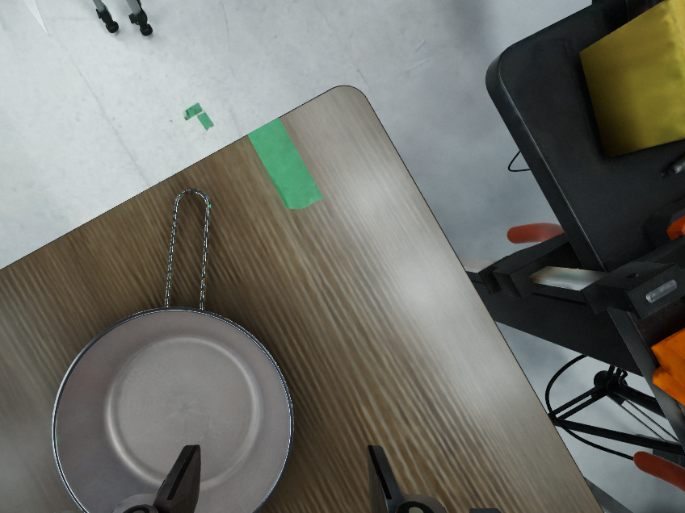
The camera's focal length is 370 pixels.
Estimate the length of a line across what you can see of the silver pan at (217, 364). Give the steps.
Actual size ≈ 12.7 cm
Edge pixels: (104, 329), (291, 448)
Size in the image = √((291 - 104)² + (448 - 329)²) = 222 px
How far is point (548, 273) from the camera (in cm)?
27.7
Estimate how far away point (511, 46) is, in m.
0.24
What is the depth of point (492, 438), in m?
0.24
